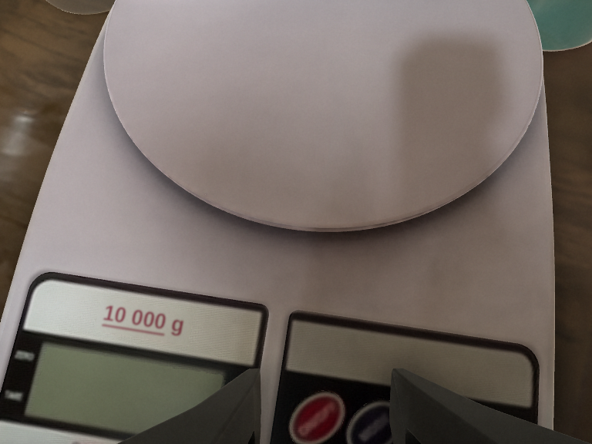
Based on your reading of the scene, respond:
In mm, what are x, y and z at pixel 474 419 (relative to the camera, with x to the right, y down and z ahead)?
(25, 28, 63)

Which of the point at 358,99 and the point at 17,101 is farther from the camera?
the point at 17,101

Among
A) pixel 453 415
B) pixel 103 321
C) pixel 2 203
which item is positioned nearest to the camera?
pixel 453 415

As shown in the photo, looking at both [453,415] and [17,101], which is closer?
[453,415]

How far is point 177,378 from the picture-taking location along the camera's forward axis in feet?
0.396

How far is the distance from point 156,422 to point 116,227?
0.056m

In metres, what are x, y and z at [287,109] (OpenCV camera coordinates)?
(-0.002, -0.034, 0.132)

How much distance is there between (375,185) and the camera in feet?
0.402

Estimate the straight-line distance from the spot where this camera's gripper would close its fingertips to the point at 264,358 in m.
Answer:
0.023

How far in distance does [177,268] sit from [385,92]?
8.1cm

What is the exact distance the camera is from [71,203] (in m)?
0.133

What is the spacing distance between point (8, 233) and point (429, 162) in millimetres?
144

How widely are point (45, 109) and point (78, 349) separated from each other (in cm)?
10.2

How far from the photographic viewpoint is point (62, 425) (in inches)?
4.68

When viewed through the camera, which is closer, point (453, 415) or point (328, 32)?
point (453, 415)

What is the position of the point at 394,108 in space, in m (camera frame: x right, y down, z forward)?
(0.029, -0.034, 0.132)

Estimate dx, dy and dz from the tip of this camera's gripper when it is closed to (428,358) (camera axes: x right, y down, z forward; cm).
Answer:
(2.9, -0.3, 1.5)

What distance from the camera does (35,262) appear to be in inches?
5.06

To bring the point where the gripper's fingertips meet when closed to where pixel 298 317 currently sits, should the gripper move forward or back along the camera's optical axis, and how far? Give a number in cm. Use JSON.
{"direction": "forward", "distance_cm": 1.9}

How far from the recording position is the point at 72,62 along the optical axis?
18.1 cm

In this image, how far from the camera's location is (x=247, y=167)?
0.124m

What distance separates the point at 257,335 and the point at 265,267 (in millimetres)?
19

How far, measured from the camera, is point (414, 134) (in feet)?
0.422

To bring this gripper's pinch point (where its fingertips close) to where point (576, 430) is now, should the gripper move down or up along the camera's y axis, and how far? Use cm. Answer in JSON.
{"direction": "down", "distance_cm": 2.2}

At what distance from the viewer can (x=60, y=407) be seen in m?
0.120

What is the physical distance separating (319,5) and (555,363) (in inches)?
5.46

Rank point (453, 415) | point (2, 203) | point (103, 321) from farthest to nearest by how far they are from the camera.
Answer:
point (2, 203)
point (103, 321)
point (453, 415)
